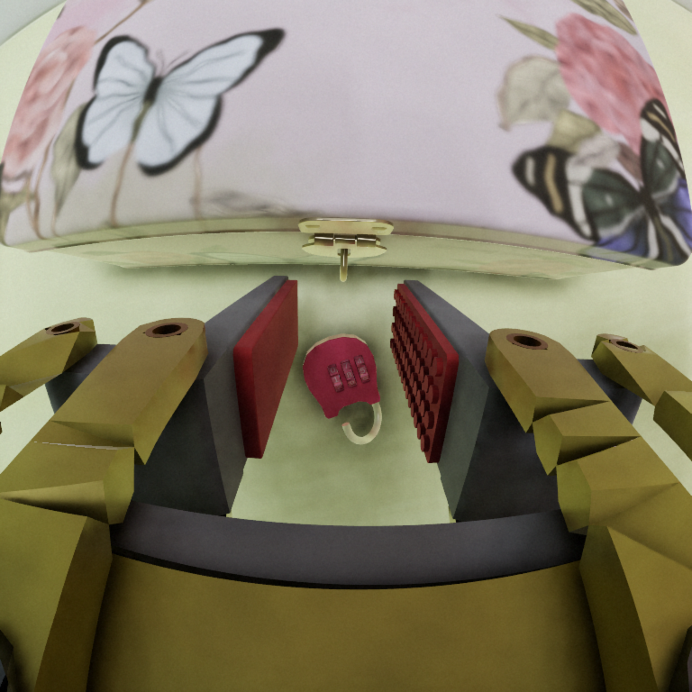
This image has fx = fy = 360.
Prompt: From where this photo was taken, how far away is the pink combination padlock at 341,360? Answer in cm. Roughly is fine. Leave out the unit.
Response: 15

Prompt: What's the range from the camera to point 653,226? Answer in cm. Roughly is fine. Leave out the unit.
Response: 8

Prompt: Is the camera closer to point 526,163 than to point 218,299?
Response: yes

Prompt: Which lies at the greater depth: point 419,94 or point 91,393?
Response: point 419,94

